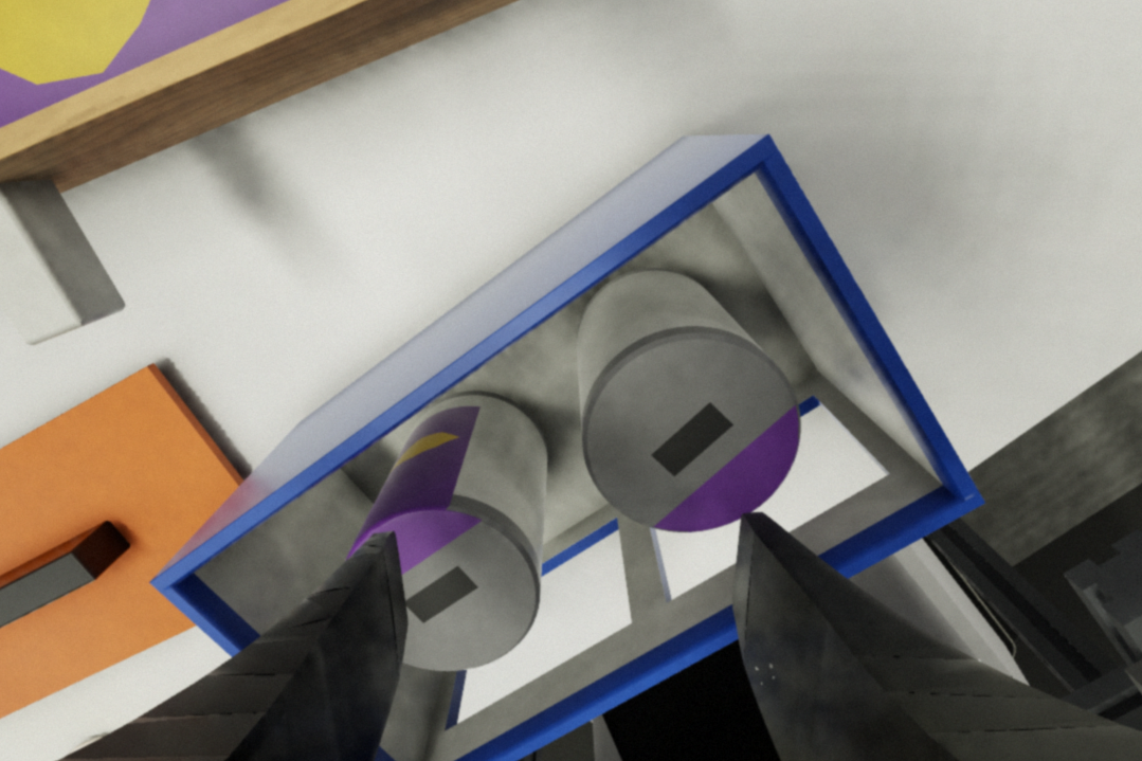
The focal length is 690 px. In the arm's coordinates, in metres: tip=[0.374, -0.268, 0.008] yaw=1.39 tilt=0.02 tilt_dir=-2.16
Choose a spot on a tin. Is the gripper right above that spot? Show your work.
Tin: pixel (648, 366)
Where the gripper would land: (566, 383)
Gap right in the image ≈ 0.016 m
Gap up in the image ≈ 0.028 m
Image right, in the arm's axes = (cos(yaw), sin(yaw)) = (cos(1.39), sin(1.39)) = (0.180, 0.984)
Image up, in the arm's axes = (-sin(yaw), cos(yaw)) = (-0.984, 0.180)
Move = gap right × image right + gap up × image up = 0.016 × (0.180, 0.984) + 0.028 × (-0.984, 0.180) = (-0.025, 0.021) m
New position = tip + move = (0.374, -0.268) + (-0.025, 0.021) = (0.349, -0.247) m
Length of the move = √((-0.025)² + 0.021²) = 0.033 m
Lined up (within 0.02 m)? 0.033 ≥ 0.02, so no
